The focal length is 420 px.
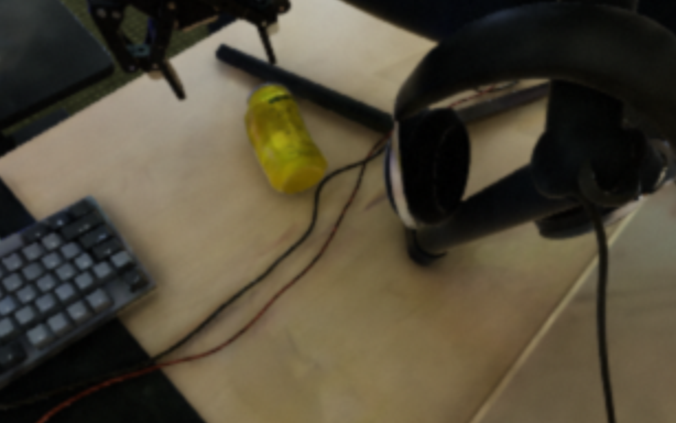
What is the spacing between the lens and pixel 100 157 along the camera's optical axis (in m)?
0.509

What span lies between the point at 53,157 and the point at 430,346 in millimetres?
483

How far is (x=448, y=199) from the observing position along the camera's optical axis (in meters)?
0.402

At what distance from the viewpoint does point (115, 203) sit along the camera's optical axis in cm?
48.4

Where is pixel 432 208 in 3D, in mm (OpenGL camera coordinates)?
(78, -5, -360)

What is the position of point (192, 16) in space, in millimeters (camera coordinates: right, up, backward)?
(-118, 147, -370)

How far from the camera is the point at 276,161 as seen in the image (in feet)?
1.586

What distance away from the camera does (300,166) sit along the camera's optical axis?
1.579 ft

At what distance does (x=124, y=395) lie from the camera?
38.5 centimetres

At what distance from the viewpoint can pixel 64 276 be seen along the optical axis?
1.315 feet

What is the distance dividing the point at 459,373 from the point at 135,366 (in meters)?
0.344

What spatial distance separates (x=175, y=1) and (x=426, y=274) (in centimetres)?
36.5

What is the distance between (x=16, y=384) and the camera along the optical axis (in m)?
0.373

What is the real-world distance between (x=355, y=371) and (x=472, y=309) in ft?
0.534

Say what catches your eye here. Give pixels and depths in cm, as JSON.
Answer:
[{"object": "yellow can", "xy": [289, 135], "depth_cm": 49.5}]
